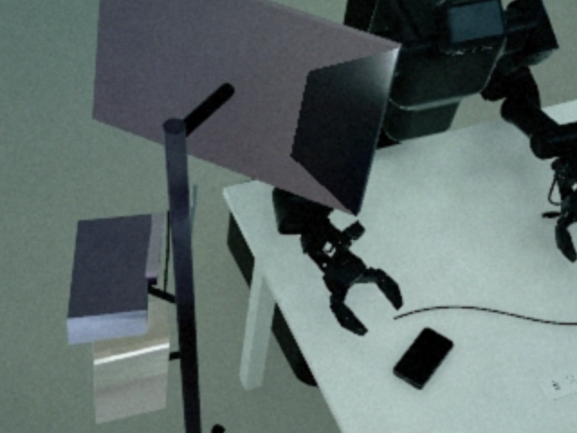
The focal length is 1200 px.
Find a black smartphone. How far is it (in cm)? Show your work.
Position in the image: (431, 352)
Opposite edges: (409, 347), (438, 369)
Apparent size = sqrt((438 - 409)^2 + (369 - 347)^2) = 36 px
Physical size: about 7.9 cm
Depth = focal length * physical size / apparent size = 1200 * 7.9 / 36 = 263.3 cm
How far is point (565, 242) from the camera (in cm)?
277.6
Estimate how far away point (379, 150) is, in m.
3.074
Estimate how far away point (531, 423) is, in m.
2.603
